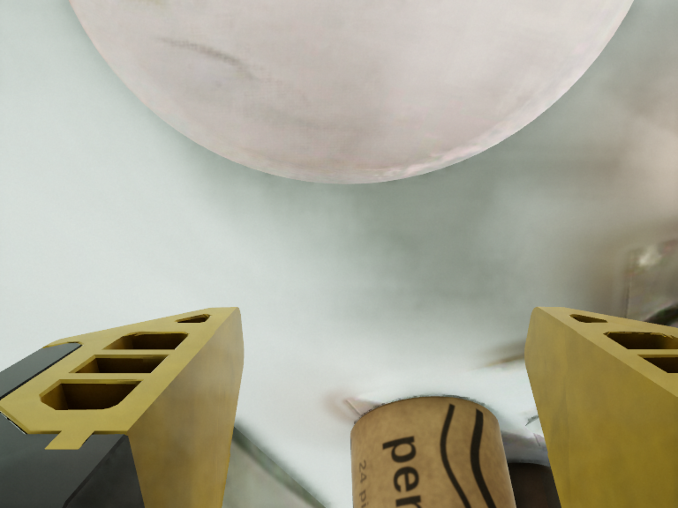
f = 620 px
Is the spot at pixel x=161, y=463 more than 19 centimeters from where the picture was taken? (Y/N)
N
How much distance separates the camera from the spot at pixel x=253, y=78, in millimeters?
around 129 millimeters
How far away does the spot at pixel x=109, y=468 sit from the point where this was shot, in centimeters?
around 6.3 centimeters
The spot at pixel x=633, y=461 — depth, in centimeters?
around 8.9 centimeters
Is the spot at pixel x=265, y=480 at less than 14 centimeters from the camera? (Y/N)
N
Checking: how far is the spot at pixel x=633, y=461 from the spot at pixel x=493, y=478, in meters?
around 0.169 meters
